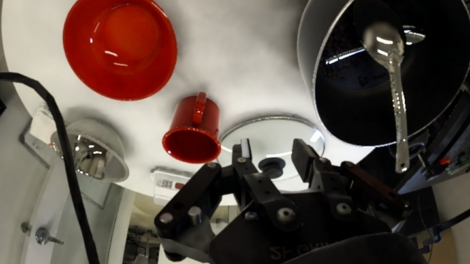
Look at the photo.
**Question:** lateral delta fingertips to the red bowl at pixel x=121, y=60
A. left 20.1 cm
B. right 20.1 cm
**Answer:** A. left 20.1 cm

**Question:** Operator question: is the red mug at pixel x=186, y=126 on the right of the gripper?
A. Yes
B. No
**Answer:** B. No

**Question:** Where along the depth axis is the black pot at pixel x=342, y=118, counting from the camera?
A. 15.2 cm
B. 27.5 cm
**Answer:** B. 27.5 cm

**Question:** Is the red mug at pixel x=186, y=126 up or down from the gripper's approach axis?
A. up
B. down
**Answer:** B. down

